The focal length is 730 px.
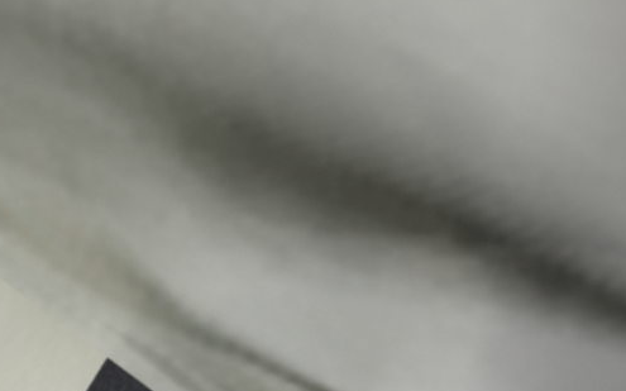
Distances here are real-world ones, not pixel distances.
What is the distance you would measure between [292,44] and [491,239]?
2.1cm

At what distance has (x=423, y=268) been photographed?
0.07 metres

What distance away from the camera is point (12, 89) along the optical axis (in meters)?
0.08

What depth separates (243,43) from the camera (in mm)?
47

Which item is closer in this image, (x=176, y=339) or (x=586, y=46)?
(x=586, y=46)

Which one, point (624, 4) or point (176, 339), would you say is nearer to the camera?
point (624, 4)

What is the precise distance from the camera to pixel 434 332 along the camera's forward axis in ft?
0.26

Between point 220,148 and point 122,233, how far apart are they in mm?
51

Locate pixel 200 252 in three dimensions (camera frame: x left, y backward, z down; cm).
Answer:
(1.5, -9.7, 0.8)

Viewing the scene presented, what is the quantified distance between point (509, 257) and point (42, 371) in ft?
5.28

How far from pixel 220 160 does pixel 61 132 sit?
0.03 metres

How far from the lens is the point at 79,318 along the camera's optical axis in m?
0.24

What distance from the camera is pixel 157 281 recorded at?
0.418 feet

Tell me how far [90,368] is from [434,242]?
5.741 feet

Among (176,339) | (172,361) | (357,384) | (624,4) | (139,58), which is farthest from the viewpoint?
(172,361)

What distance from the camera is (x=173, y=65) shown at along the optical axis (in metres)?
0.05

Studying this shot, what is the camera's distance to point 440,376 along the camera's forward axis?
0.305 ft

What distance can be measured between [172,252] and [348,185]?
53 mm

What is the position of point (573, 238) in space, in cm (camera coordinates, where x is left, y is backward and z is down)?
(-1.7, -4.8, 0.3)

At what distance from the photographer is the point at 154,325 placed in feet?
0.58

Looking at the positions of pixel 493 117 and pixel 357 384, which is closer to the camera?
pixel 493 117

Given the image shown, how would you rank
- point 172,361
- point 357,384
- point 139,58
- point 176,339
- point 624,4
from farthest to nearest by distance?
1. point 172,361
2. point 176,339
3. point 357,384
4. point 139,58
5. point 624,4

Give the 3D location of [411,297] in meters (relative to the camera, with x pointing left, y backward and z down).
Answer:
(-0.010, -0.073, 0.010)
